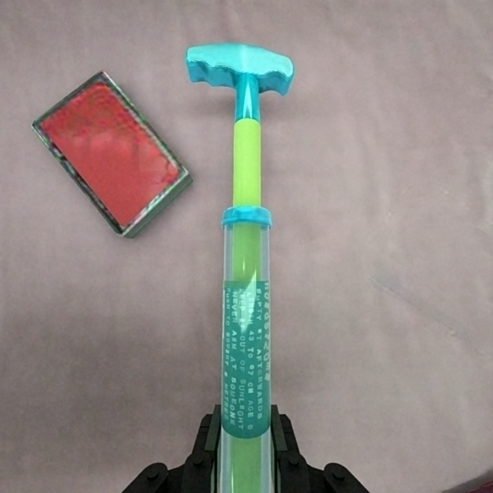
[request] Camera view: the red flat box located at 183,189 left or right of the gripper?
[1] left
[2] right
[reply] [1] left
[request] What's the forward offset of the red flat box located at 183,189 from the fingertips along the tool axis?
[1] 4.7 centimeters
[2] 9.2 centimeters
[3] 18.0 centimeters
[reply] [1] 4.7 centimeters
